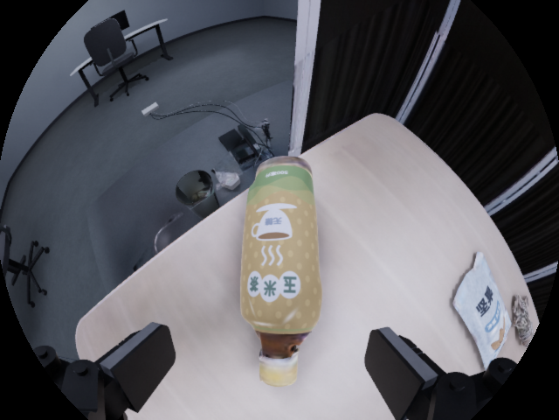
the point at (399, 267) side relative to gripper (left/right):
Right.
TCP lateral offset to the point at (348, 141):
Right 11cm.
end effector tip to the yellow tea bottle located at (271, 278) distance:
7cm.
remaining stroke from the jaw tips to the point at (399, 267):
12cm.
